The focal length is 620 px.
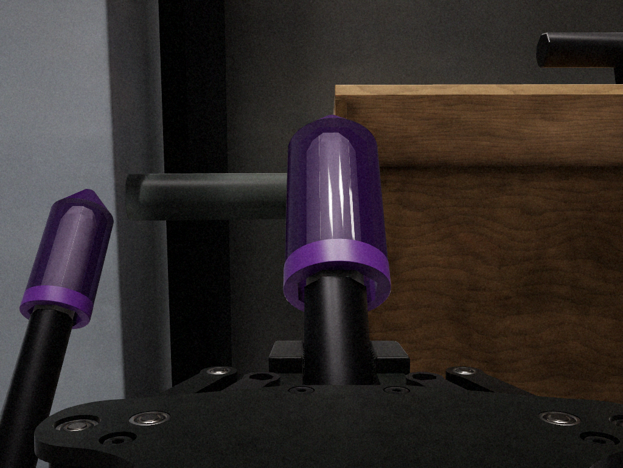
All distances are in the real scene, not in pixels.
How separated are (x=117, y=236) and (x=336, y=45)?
31.0cm

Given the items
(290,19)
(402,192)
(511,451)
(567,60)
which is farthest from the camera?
(290,19)

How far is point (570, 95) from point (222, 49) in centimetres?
46.8

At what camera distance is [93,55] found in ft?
1.583

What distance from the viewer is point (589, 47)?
0.898 ft

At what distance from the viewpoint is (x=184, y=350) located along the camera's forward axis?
784 mm

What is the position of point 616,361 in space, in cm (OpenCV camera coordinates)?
(15.5, 6.4, 31.3)

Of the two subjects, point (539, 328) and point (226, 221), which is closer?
point (539, 328)

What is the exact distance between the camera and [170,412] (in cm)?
9.3

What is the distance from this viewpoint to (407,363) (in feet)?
0.455

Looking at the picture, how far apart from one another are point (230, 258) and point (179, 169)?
14.3cm

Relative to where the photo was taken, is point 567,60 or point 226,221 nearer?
point 567,60

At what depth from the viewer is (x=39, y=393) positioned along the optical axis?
238mm

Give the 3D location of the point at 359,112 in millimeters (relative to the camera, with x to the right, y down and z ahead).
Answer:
(21, -53, 271)

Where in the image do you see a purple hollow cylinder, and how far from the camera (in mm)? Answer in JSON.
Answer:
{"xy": [80, 231], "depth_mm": 273}

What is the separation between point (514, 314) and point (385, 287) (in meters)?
0.179

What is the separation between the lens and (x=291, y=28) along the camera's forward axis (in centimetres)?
64.7

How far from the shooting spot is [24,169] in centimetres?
49.1
